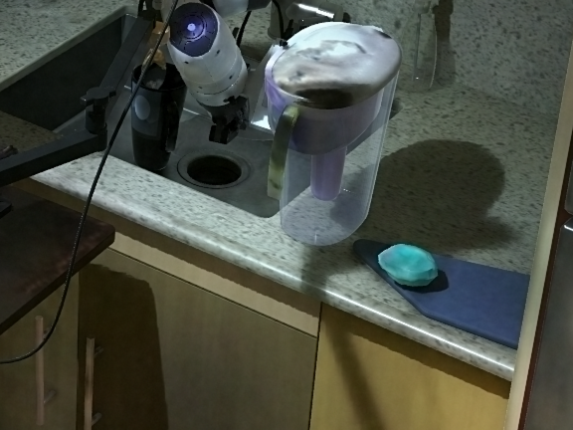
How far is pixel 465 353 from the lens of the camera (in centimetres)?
247.9

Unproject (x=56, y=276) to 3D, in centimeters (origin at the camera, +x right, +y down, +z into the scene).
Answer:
(-30.2, 8.0, 255.6)

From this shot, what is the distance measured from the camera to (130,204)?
2.695 metres

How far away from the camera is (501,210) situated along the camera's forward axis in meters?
2.749

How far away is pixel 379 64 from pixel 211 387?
56.7 centimetres

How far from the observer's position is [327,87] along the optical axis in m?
2.477

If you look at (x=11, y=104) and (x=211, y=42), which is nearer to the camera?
(x=211, y=42)

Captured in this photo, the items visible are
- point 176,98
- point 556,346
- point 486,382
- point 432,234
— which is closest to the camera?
point 556,346

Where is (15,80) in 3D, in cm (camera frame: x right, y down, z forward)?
(-41.5, -20.6, 298.0)

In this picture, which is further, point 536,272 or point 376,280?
point 376,280

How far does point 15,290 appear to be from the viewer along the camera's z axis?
8.280 ft

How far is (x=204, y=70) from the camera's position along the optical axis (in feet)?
8.484

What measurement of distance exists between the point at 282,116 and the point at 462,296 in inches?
13.29

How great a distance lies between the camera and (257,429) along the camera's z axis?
278.8 centimetres

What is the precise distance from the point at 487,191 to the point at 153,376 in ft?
1.830

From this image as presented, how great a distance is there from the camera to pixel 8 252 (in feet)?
8.507

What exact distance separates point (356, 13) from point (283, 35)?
0.387 m
